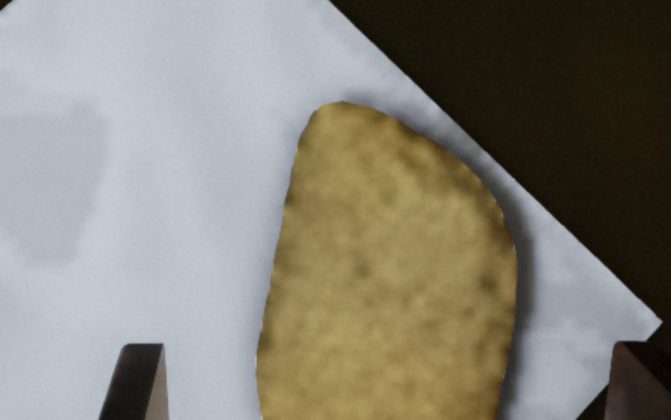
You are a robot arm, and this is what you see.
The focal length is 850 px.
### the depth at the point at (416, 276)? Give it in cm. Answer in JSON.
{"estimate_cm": 21.4}

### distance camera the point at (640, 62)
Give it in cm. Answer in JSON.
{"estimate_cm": 23.6}

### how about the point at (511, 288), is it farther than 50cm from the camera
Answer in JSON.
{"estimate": false}

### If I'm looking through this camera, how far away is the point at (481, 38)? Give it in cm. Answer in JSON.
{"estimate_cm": 23.4}

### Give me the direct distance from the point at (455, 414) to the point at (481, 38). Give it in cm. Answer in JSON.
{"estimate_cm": 10.0}

